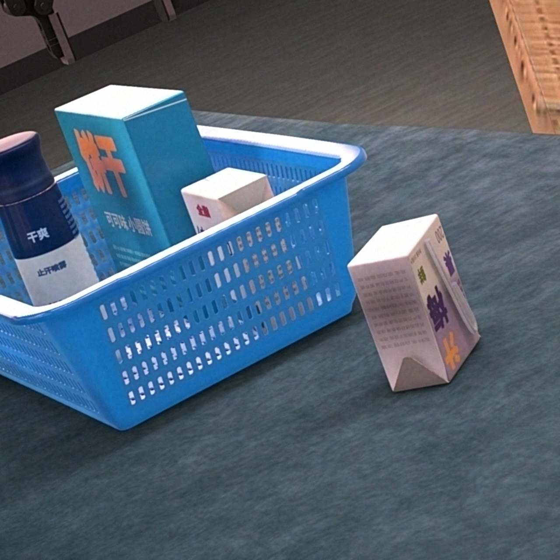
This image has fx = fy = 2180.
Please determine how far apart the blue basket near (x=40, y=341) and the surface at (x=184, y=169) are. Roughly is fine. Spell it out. nineteen centimetres
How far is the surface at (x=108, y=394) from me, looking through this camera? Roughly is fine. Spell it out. one hundred forty-one centimetres
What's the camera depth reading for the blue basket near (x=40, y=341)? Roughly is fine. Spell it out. one hundred forty-three centimetres
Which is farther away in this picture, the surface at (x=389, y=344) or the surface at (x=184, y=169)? the surface at (x=184, y=169)
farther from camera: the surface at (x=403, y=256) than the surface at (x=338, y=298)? no
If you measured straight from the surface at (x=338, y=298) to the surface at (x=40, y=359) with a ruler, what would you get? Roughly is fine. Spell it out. twenty-one centimetres
